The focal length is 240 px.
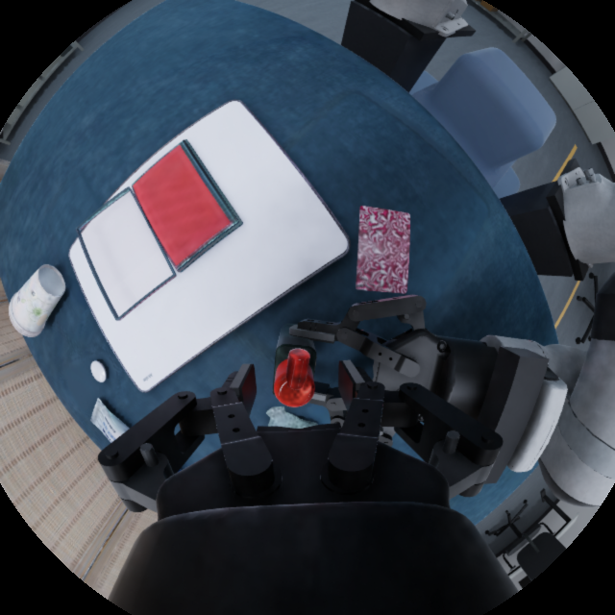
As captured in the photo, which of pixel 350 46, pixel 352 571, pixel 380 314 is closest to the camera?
pixel 352 571

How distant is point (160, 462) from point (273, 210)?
21.3cm

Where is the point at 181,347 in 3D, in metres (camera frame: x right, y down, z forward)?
(-0.132, 0.042, 0.229)

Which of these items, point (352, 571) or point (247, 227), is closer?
point (352, 571)

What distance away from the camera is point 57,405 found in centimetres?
31.7

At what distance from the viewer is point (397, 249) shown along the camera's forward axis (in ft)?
0.76

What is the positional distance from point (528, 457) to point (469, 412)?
5.9 cm

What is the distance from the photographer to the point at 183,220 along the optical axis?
204 millimetres

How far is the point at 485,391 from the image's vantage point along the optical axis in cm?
13.5

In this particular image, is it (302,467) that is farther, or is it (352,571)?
(302,467)

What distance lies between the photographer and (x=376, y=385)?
0.348ft

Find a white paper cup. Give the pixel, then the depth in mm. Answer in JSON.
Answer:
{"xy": [45, 295], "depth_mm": 176}

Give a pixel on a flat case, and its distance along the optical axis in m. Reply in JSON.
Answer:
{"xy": [118, 255], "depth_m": 0.200}

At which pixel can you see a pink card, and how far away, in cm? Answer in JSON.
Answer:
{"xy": [387, 259], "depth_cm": 23.3}

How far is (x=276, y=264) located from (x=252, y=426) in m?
0.17

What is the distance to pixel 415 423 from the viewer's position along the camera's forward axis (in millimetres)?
101

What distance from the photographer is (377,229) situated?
22.9 cm

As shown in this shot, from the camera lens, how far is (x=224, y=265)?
0.726 feet

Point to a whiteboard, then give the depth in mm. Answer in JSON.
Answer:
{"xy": [271, 212], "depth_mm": 217}

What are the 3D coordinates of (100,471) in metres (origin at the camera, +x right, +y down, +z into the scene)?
(-0.535, 0.423, 0.363)

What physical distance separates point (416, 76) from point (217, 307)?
0.64m
